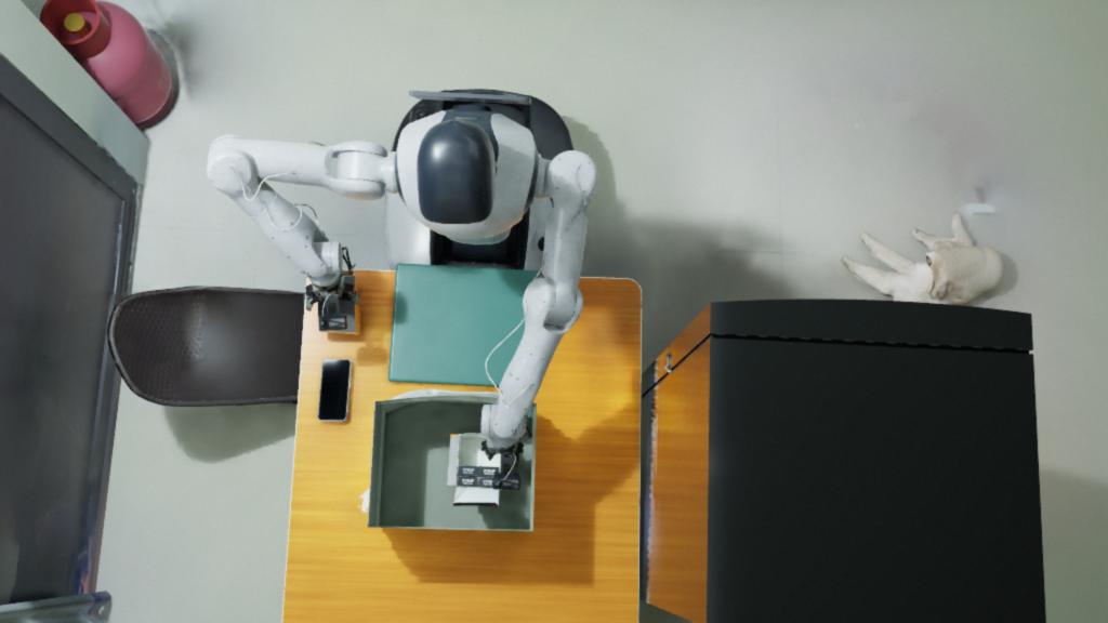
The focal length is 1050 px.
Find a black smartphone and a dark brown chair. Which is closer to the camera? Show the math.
Black smartphone: at (330, 388), depth ≈ 277.8 cm
Dark brown chair: at (196, 340), depth ≈ 319.8 cm
Compare the depths: 277.8 < 319.8
Closer to the camera: black smartphone
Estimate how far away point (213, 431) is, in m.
3.510
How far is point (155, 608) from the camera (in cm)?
339.3
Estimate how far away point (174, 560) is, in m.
3.424
